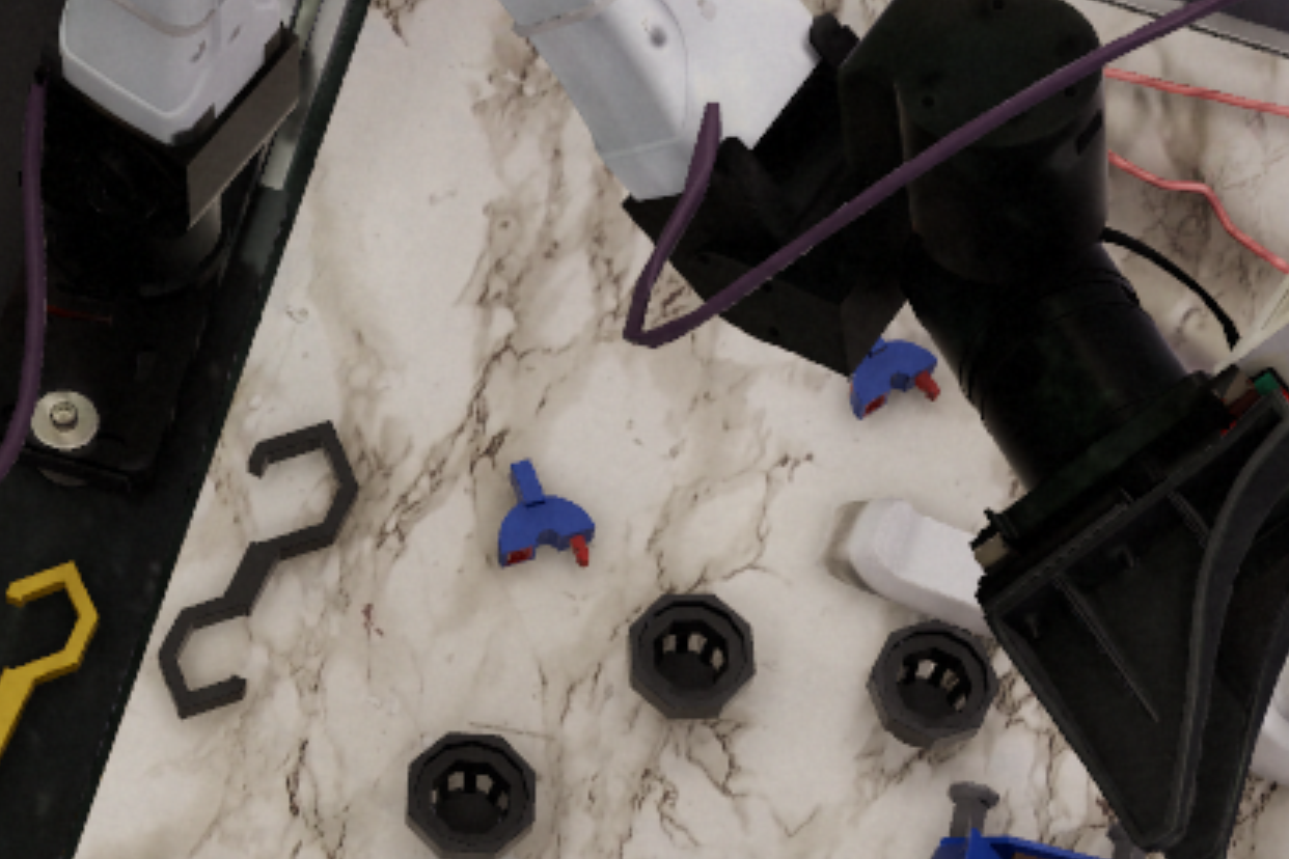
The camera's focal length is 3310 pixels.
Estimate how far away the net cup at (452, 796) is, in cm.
119.0
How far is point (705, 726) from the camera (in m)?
1.259
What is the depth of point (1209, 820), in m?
0.919
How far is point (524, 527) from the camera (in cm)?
125.7
